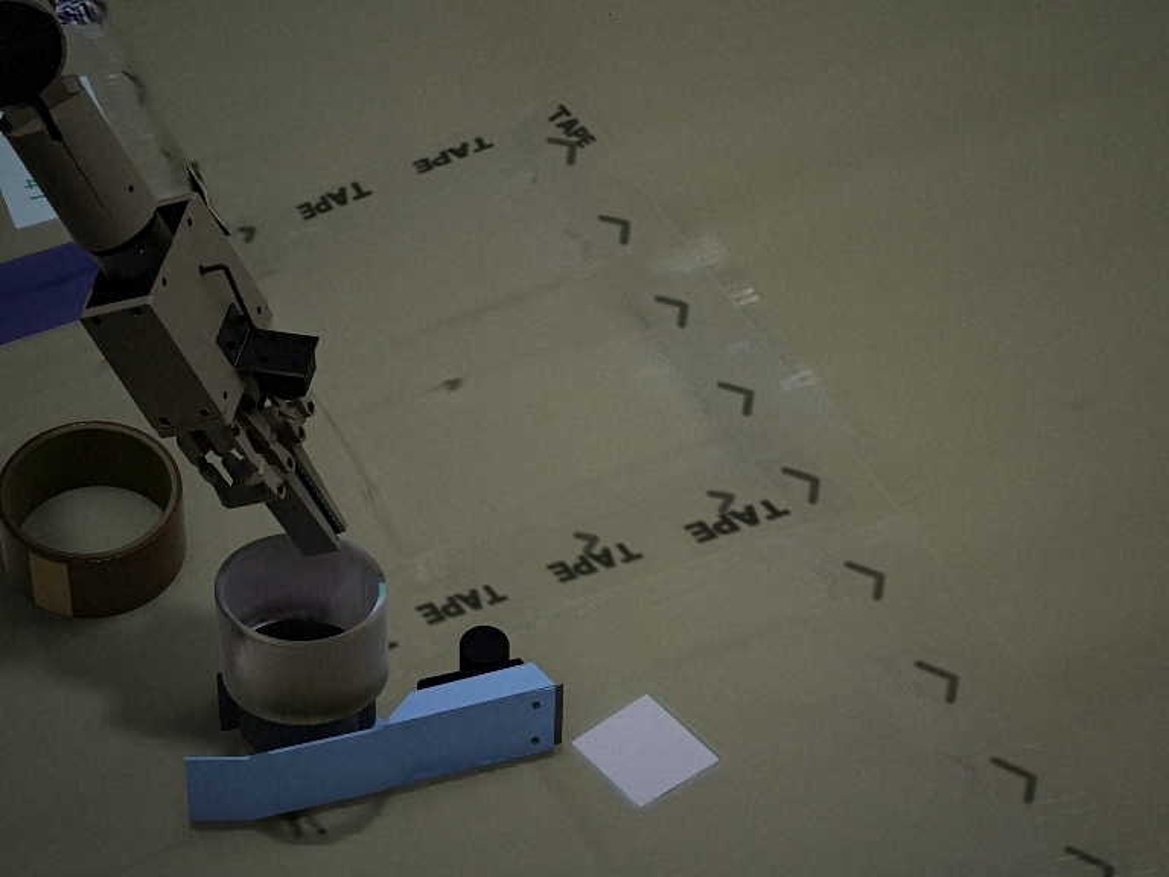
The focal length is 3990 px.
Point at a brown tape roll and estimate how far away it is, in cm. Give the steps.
Pixel: (160, 551)
Opposite edges: (93, 420), (93, 617)
Apparent size = 617 - 420 = 197 px
Real size ~ 11.0 cm
Depth = focal length * real size / apparent size = 3990 * 11.0 / 197 = 222.8 cm
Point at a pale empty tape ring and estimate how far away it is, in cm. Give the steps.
Pixel: (242, 594)
Opposite edges: (218, 631), (388, 626)
Apparent size = sqrt((388 - 218)**2 + (631 - 626)**2) = 170 px
Real size ~ 8.4 cm
Depth = focal length * real size / apparent size = 3990 * 8.4 / 170 = 197.2 cm
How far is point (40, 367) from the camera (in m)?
2.248
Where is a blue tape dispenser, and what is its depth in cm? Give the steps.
Pixel: (487, 701)
Opposite edges: (248, 744), (562, 687)
Apparent size = sqrt((562 - 248)**2 + (744 - 687)**2) = 319 px
Real size ~ 16.7 cm
Depth = focal length * real size / apparent size = 3990 * 16.7 / 319 = 208.9 cm
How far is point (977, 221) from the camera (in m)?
2.340
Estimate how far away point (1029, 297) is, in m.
2.301
